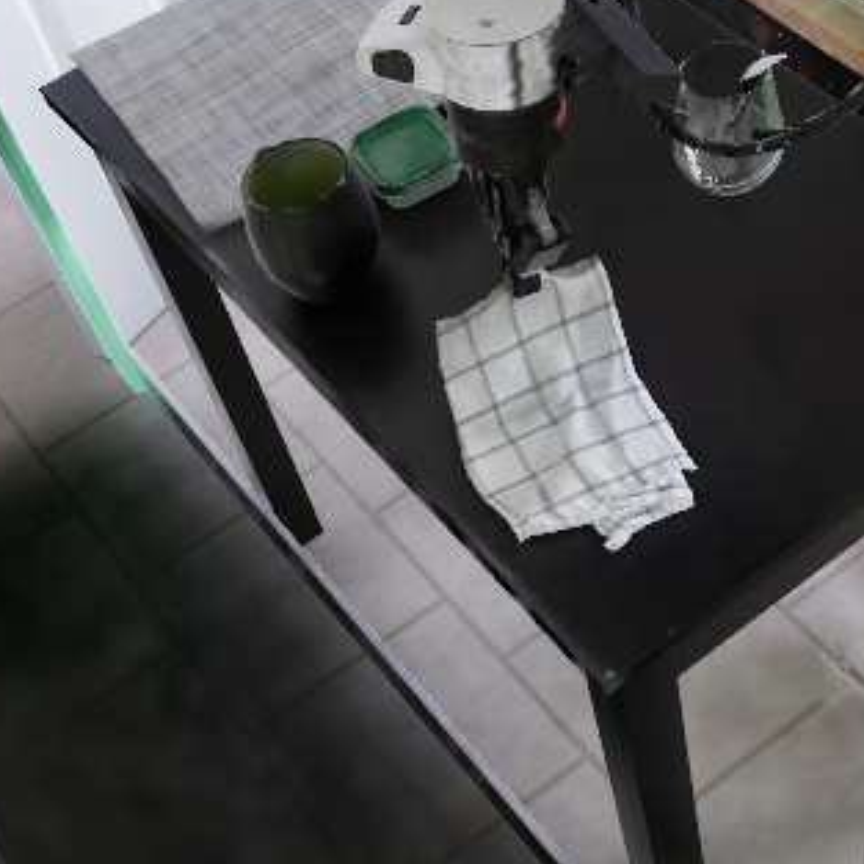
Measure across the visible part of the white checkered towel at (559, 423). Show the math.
Real size ≈ 20.9 cm
Endpoints: (496, 286), (617, 548)
Size in pixels = √((617 − 496)² + (548 − 286)²) = 289 px
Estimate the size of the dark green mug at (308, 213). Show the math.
Real size ≈ 13.2 cm
Endpoints: (284, 141), (337, 300)
Size in pixels = √((337 − 284)² + (300 − 141)²) = 168 px
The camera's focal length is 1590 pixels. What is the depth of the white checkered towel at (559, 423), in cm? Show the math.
Depth = focal length × real size ÷ size in pixels = 1590 × 20.9 ÷ 289 = 115.0 cm
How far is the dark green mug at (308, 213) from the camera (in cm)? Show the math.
Depth = focal length × real size ÷ size in pixels = 1590 × 13.2 ÷ 168 = 124.9 cm
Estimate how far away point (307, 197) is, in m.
1.338
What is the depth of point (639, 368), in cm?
123.8
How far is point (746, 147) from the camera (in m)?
1.060
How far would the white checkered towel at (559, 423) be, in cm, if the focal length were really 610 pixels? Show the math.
Depth = focal length × real size ÷ size in pixels = 610 × 20.9 ÷ 289 = 44.1 cm
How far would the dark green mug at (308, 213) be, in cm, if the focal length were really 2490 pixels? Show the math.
Depth = focal length × real size ÷ size in pixels = 2490 × 13.2 ÷ 168 = 195.6 cm
